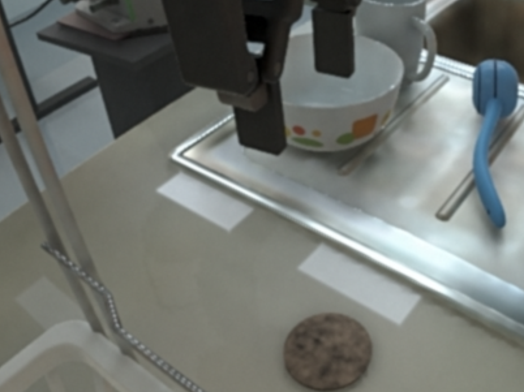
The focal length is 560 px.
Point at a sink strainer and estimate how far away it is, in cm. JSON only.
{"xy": [320, 347], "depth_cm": 35.5}
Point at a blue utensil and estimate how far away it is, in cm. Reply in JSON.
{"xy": [495, 80], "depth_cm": 47.6}
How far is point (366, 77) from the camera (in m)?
0.531
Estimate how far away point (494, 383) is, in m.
0.321
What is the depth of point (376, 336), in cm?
35.9
